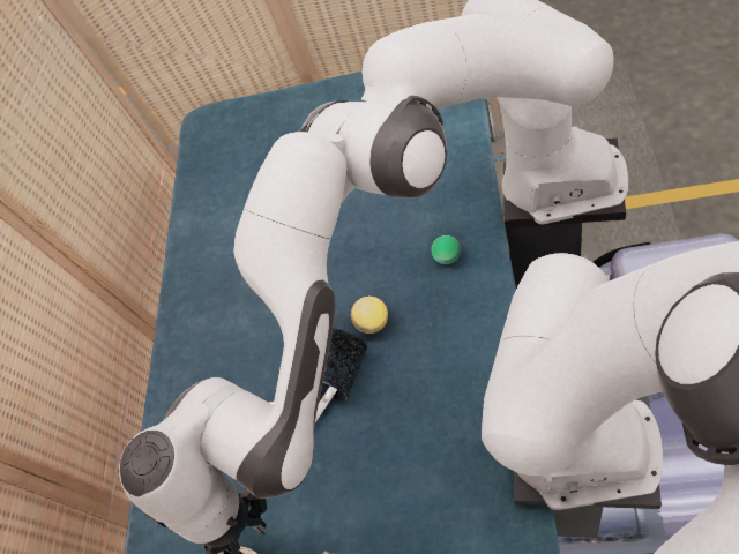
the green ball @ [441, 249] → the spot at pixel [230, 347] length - 1.4 feet
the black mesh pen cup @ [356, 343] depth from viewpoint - 3.8 feet
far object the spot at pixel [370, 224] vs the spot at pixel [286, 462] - the spot at pixel [370, 224]
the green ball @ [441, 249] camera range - 4.0 feet
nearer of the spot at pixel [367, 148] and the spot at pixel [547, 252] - the spot at pixel [367, 148]
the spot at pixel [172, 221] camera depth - 4.9 feet
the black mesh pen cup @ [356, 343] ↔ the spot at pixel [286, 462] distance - 1.3 feet
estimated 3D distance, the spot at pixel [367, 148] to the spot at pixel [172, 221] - 2.7 feet
